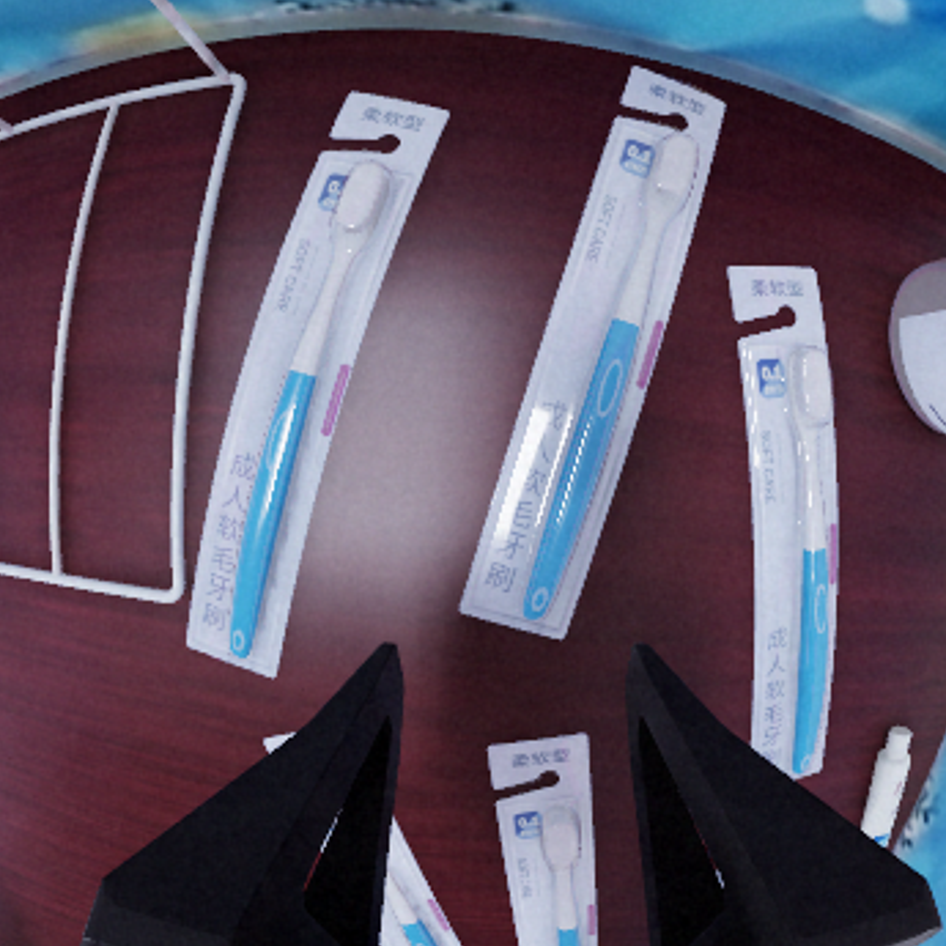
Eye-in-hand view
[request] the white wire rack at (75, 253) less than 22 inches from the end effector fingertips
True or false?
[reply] true
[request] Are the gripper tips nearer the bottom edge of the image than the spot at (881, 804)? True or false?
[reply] false
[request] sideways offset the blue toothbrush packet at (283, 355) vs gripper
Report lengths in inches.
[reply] 3.1 inches left
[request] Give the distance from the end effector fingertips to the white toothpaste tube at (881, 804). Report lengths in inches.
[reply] 9.6 inches
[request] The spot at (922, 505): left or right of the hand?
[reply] right
